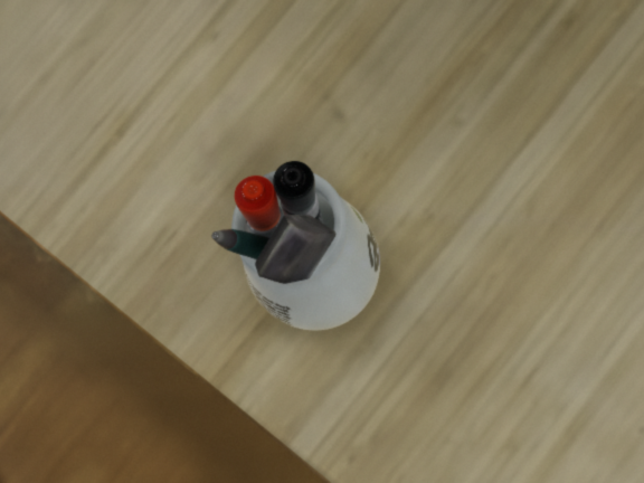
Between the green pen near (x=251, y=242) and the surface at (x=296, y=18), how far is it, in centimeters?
20.6

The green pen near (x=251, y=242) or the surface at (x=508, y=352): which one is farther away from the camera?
surface at (x=508, y=352)

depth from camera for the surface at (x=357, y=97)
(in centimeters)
75.8

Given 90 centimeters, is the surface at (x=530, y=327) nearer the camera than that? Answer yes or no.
Yes.

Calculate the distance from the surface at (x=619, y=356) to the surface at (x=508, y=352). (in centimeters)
5.7

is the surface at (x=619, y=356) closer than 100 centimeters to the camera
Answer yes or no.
Yes.

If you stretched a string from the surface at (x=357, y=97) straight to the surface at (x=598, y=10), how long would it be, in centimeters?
14.0

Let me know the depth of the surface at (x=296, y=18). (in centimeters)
77.6

